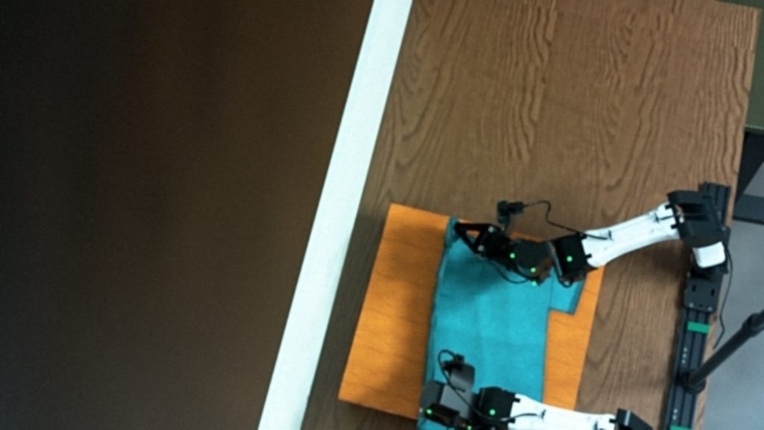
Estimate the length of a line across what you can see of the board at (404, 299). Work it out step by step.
True span: about 43.5 cm
Endpoints: (377, 409), (427, 212)
Span in pixels = sqrt((427 - 377)^2 + (409 - 212)^2) = 203 px
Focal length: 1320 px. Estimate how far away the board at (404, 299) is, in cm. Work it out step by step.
Distance = focal length * true span / span in pixels = 1320 * 43.5 / 203 = 282.9 cm
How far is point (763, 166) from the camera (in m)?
3.728
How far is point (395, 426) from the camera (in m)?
2.750
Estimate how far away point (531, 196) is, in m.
2.921
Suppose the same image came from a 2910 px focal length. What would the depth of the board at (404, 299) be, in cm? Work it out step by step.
Distance = focal length * true span / span in pixels = 2910 * 43.5 / 203 = 623.6 cm
